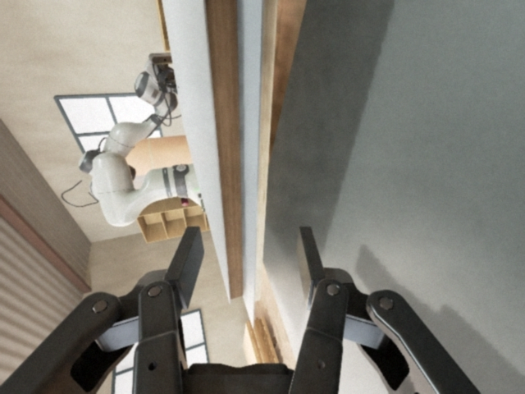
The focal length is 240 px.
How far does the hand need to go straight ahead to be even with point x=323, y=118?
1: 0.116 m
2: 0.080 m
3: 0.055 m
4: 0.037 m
3

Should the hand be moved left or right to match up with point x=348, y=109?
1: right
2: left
1

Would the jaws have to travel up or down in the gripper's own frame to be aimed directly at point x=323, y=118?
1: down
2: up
2

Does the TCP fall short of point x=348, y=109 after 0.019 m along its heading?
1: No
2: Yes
2

